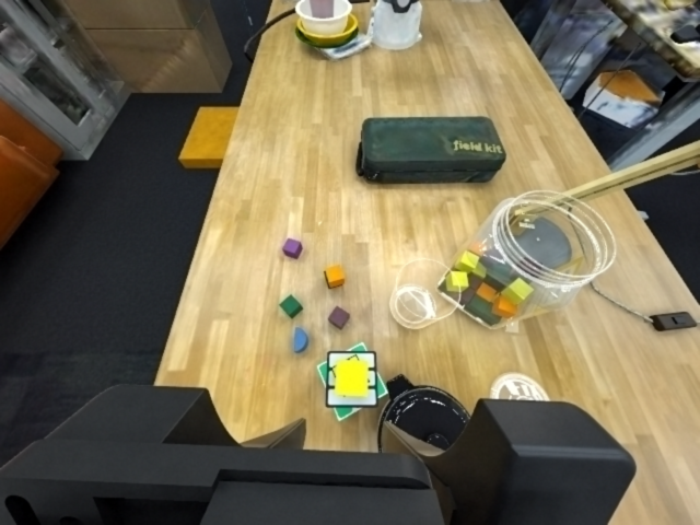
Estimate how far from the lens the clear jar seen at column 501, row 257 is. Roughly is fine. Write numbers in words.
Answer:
Twenty-eight centimetres
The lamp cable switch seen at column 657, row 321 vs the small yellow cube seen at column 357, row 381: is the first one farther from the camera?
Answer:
Yes
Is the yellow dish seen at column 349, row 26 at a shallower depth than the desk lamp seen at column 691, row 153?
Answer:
No
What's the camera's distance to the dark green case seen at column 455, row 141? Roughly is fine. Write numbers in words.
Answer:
Fifty-one centimetres
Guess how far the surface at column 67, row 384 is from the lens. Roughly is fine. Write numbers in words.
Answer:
One hundred centimetres
